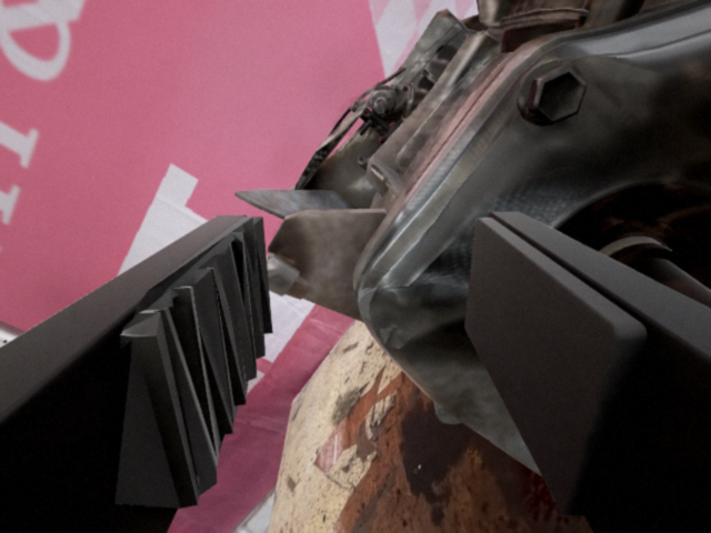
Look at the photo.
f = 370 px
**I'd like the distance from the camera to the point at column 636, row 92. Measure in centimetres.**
8.7 cm

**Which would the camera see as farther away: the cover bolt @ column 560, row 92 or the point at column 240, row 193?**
the point at column 240, row 193

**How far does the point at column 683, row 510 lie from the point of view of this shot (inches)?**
1.2 in

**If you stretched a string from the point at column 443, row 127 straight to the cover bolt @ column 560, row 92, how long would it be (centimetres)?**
6.1 cm

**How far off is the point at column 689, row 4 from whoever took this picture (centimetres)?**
9.2 cm

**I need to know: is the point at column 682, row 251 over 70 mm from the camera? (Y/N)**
Y

